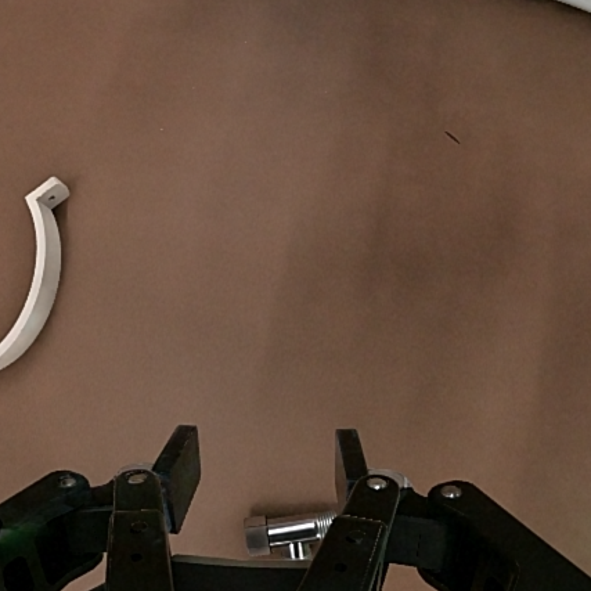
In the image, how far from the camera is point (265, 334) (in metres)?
0.29

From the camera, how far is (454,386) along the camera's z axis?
28.9 centimetres

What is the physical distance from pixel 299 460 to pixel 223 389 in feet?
0.22

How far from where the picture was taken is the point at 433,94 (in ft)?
1.06

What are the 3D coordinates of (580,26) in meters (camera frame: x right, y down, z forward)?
(0.288, -0.269, 0.342)

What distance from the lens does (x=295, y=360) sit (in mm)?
292

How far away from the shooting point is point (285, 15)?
0.33 meters

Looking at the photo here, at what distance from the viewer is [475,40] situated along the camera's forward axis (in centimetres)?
33.4

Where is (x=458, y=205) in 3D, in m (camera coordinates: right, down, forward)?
(0.117, -0.064, 0.309)

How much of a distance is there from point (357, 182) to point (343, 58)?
0.358 ft

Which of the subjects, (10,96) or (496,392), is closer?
(496,392)

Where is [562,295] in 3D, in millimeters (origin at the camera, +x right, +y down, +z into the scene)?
(198, 1, 300)

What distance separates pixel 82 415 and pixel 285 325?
0.506 feet

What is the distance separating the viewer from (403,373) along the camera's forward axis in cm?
29.1

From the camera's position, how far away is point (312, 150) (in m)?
0.31

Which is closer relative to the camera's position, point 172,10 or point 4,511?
point 4,511

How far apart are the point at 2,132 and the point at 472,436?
0.44 meters

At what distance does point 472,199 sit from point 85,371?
0.30m

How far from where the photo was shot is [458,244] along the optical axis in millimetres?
305

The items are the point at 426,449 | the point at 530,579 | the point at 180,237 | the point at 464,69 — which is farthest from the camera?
the point at 464,69

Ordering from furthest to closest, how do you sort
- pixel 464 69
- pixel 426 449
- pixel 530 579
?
1. pixel 464 69
2. pixel 426 449
3. pixel 530 579

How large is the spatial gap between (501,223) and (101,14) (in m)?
0.39
